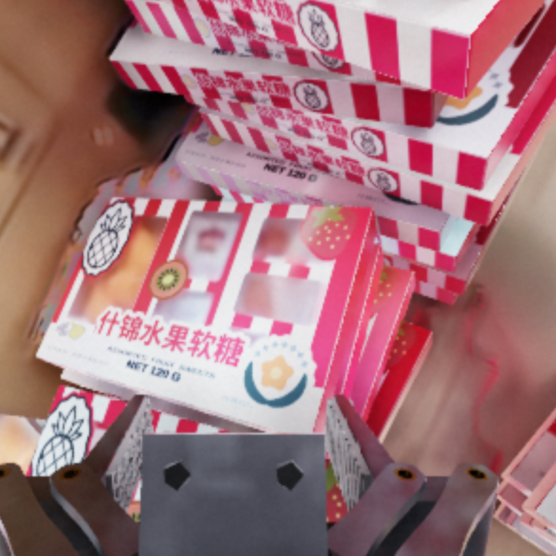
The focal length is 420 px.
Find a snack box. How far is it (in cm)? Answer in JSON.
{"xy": [272, 359], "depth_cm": 22.1}
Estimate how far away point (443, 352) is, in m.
0.326
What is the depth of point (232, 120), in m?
0.280
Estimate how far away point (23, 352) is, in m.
0.308
